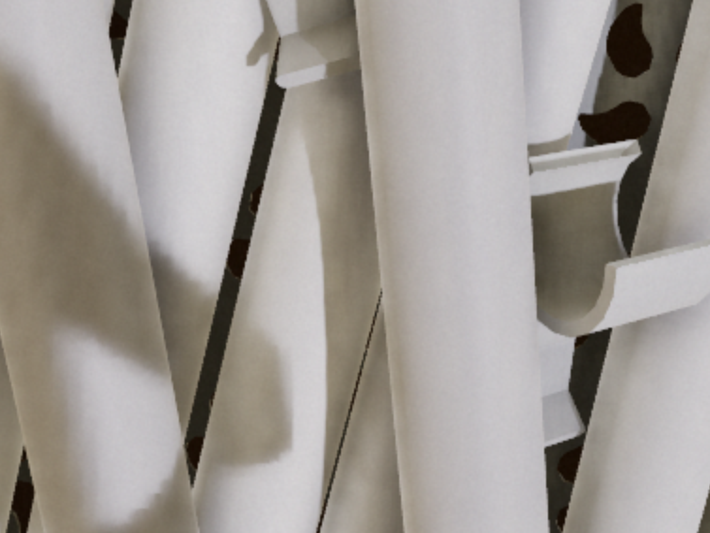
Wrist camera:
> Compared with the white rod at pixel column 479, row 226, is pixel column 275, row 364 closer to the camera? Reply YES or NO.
NO
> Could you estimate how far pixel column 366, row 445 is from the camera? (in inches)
~6.3 in
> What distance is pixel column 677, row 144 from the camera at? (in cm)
~14.5 cm
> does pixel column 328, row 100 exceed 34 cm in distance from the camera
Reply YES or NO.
NO
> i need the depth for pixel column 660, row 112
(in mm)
~156 mm
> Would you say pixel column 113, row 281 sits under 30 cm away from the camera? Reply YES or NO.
YES
